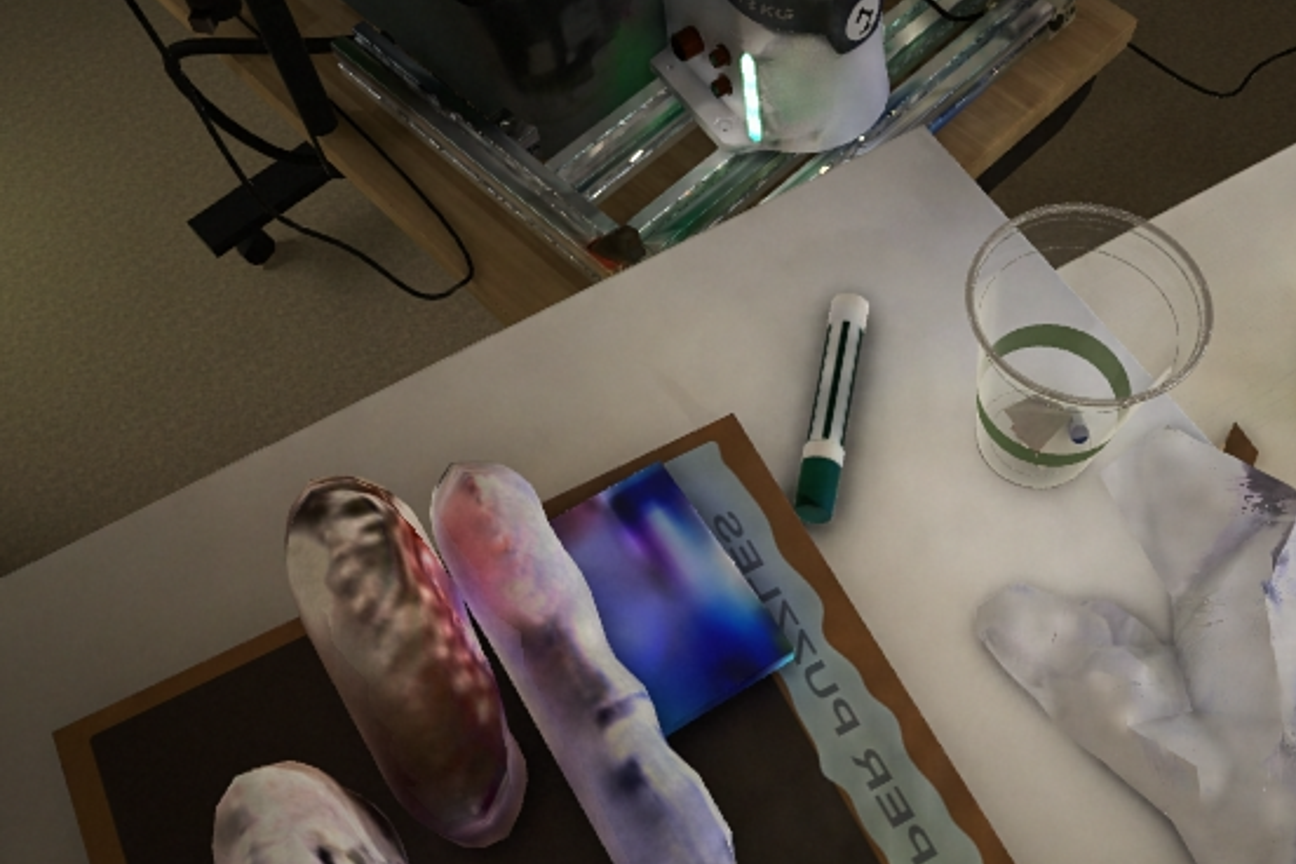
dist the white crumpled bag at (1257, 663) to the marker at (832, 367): 222 mm
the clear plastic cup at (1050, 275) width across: 102 mm
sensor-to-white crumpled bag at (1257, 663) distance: 478 mm
